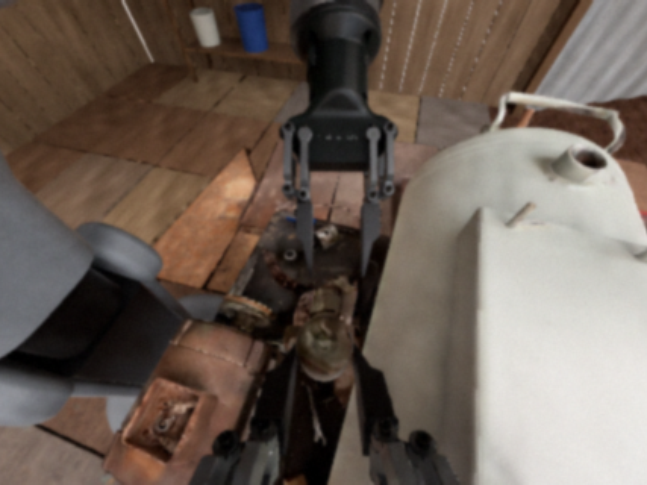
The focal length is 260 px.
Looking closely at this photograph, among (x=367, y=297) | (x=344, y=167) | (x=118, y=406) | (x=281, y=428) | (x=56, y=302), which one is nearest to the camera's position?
(x=281, y=428)

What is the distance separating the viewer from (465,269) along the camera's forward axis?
208 millimetres

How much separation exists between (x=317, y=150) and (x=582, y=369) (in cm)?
21.9

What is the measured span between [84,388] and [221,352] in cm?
25.4

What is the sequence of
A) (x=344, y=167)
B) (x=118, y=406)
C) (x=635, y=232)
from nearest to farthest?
(x=344, y=167)
(x=635, y=232)
(x=118, y=406)

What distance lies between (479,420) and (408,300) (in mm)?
124

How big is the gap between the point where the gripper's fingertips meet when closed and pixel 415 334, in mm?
104

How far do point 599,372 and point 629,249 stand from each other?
0.110 meters

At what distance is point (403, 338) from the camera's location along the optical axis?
0.232m

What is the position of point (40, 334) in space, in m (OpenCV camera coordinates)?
(-0.347, 0.112, 0.315)

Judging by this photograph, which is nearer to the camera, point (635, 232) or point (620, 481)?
point (620, 481)

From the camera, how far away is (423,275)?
0.848 ft

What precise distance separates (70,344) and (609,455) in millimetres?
543

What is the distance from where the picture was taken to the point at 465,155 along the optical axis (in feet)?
1.063

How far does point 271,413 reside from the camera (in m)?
0.104

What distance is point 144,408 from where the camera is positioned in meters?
0.314

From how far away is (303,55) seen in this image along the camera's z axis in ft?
0.692

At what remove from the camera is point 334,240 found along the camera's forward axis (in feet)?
2.071

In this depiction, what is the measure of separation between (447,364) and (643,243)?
222 millimetres

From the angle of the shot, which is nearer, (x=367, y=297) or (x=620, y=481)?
(x=620, y=481)

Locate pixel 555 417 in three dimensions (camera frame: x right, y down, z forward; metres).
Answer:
(0.124, 0.093, 0.136)

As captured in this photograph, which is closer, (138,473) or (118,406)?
(138,473)

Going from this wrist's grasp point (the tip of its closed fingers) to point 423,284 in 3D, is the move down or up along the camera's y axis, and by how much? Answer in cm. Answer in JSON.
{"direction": "up", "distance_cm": 2.4}

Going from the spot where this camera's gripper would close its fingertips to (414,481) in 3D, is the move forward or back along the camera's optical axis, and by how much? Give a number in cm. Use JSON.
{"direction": "back", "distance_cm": 8.9}

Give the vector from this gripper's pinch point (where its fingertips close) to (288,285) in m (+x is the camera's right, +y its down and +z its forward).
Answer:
(-0.078, 0.032, 0.413)

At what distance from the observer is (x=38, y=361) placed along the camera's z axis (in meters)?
0.365

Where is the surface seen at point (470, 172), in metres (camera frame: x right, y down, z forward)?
(0.176, -0.084, 0.302)
